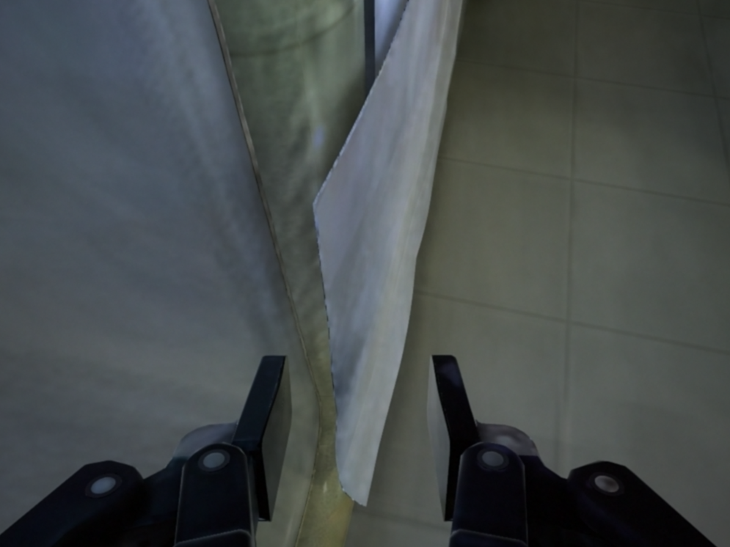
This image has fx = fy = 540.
Does the camera see the paper towel at (364, 237) from a shorter distance than the point at (409, 344)? Write 1 for yes and 0 for no. 1
Could you tell me how far apart the point at (409, 344) and the paper towel at (364, 237) really are? 17.1 cm
Compute the depth of the point at (350, 273) in camera coordinates. 12.5 cm
Say which is nearer to the lens: the point at (325, 165) or the point at (397, 235). the point at (325, 165)
Please tell me the depth of the point at (347, 89) as seen from the camera. 10.5 cm
Compared with the point at (9, 388), is the point at (142, 524) farther from the camera? Write 1 for yes and 0 for no. 0
